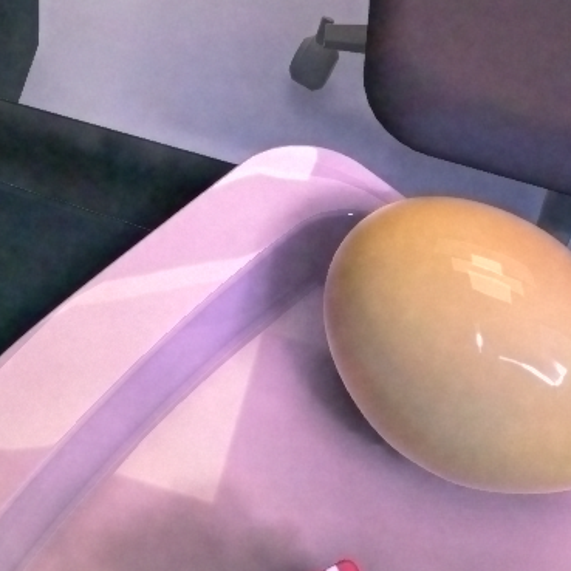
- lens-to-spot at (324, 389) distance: 0.185 m.
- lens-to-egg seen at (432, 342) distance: 0.151 m.
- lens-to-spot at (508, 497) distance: 0.183 m.
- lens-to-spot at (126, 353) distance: 0.169 m.
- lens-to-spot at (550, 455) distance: 0.153 m.
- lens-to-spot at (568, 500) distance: 0.186 m.
